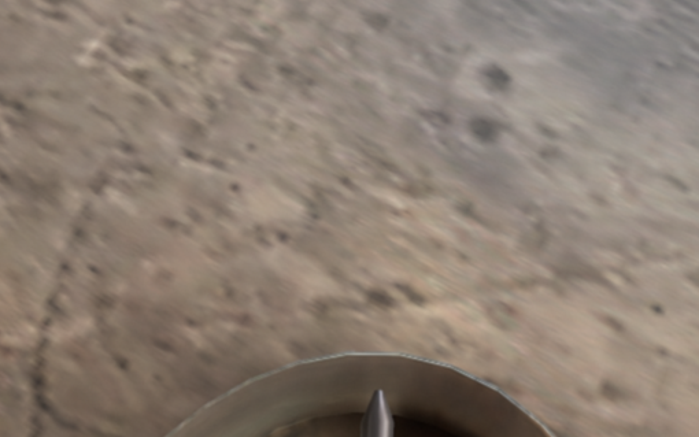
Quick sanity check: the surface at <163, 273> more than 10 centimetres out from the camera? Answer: yes
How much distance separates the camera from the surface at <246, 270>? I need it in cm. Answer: 24.5 centimetres
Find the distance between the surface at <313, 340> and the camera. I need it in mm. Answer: 236 millimetres
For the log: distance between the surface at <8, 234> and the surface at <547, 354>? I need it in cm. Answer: 15.4 centimetres
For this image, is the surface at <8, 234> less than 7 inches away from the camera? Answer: no
